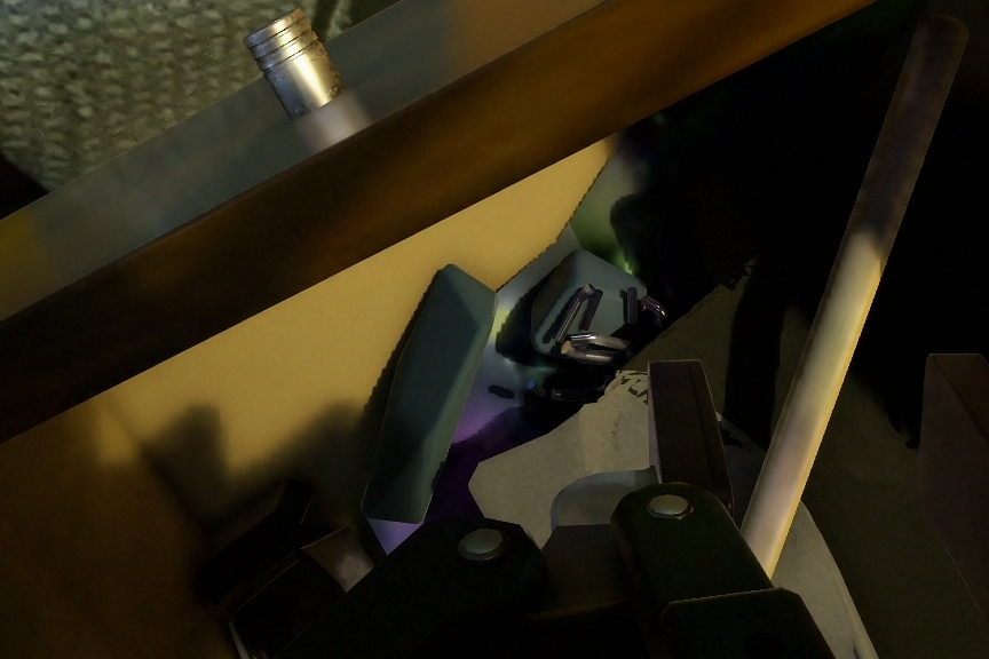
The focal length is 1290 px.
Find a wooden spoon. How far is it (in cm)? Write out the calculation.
Location: (936, 52)
Edge pixels: (826, 285), (872, 301)
Size in the image = sqrt((872 - 826)^2 + (301 - 285)^2) = 49 px
Real size: about 1.1 cm
Distance = focal length * real size / size in the image = 1290 * 1.1 / 49 = 29.0 cm
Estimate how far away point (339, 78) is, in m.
0.23
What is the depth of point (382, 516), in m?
0.36
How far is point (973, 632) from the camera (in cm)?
33.5
